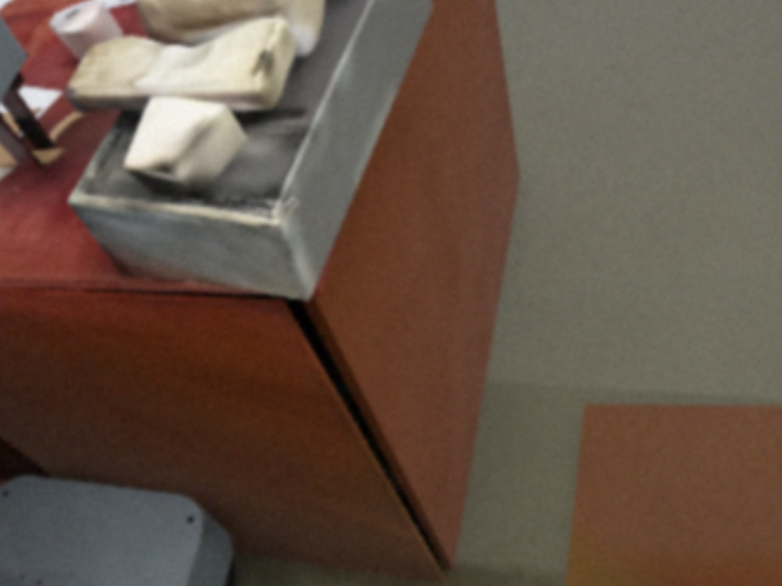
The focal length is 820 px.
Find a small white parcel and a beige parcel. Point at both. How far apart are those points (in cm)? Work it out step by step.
Small white parcel: pixel (166, 149), depth ≈ 75.0 cm
Beige parcel: pixel (130, 78), depth ≈ 81.9 cm
Gap in the image plane ≈ 10.2 cm
Depth gap = 81.9 - 75.0 = 6.9 cm
Straight-line distance = sqrt(gap in the image plane^2 + depth gap^2) = sqrt(10.2^2 + 6.9^2) = 12.3 cm
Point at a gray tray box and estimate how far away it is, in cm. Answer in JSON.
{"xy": [248, 245], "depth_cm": 80.9}
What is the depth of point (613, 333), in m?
1.855
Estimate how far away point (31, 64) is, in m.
1.254
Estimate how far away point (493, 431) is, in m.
1.814
